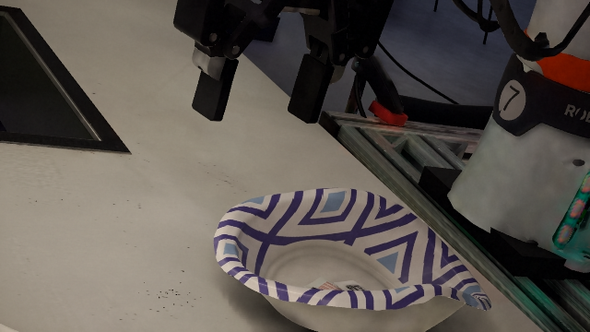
Would the point at x=127, y=107 be farther from the viewpoint than the patterned dish at pixel x=305, y=223?
Answer:
Yes
What's farther from the viewpoint: the point at x=11, y=17 or the point at x=318, y=272?
Answer:
The point at x=11, y=17
Work out how far the point at x=254, y=125 is from the camera's viewpoint. Give it in inches. A rough figure will do.
Answer:
40in
